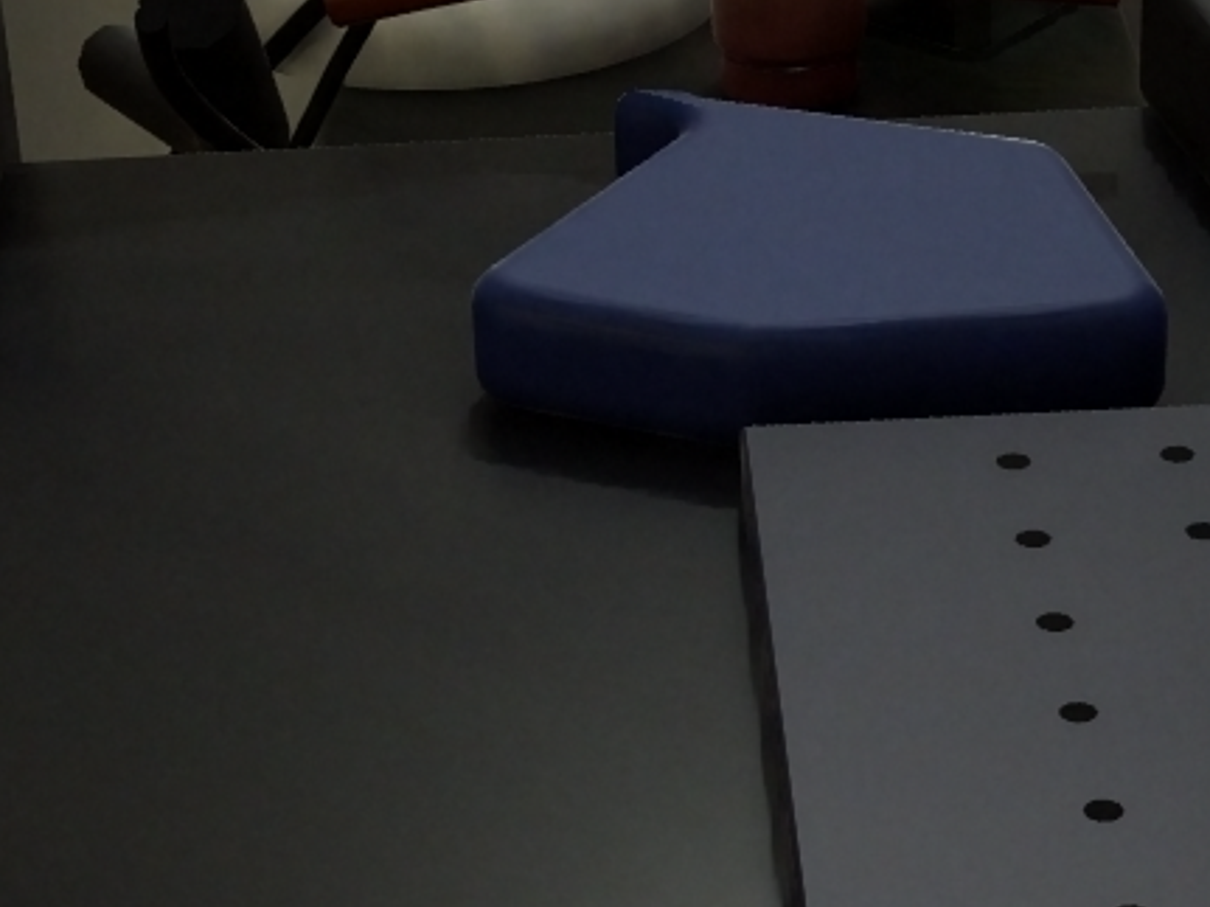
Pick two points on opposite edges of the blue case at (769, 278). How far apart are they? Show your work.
Actual size ~ 10.8 cm
Edge pixels: (522, 244), (1167, 333)
Size in the image = sqrt((1167 - 522)**2 + (333 - 244)**2) = 651 px
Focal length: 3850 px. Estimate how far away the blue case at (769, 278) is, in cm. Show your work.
Depth = focal length * actual size / size in the image = 3850 * 10.8 / 651 = 63.9 cm
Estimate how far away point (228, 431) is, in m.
0.64
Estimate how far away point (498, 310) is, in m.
0.63
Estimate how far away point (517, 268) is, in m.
0.63
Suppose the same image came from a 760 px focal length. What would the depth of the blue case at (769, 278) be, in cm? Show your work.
Depth = focal length * actual size / size in the image = 760 * 10.8 / 651 = 12.6 cm
